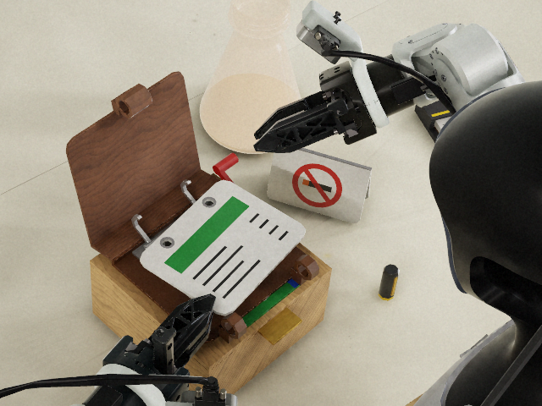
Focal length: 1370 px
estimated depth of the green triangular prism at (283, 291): 45 inches.
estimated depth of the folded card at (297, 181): 50 inches.
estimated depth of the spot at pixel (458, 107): 44 inches.
